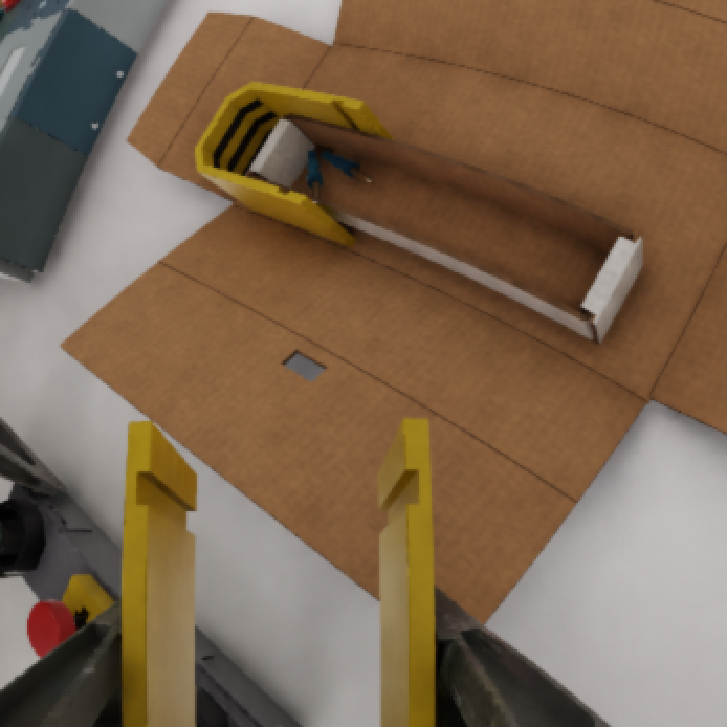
What is the distance between the camera and the tray @ (554, 269)?
=> I'd say 10.7 inches.
How far does the spot at (619, 61) lie from the point of view of this shot?
=> It's 10.7 inches away.
What's the range from the camera to the spot at (485, 74)?
=> Maybe 12.5 inches.
Estimate the distance between the camera and the spot at (348, 185).
=> Somewhere near 13.1 inches.
Of the spot at (223, 637) and the spot at (489, 485), which one is farther from the camera?
=> The spot at (223, 637) is further.
Q: distance between the spot at (223, 637) and the tray @ (554, 269)?
=> It comes to 9.6 inches.
distance from camera to the spot at (290, 101)?
=> 12.3 inches from the camera.
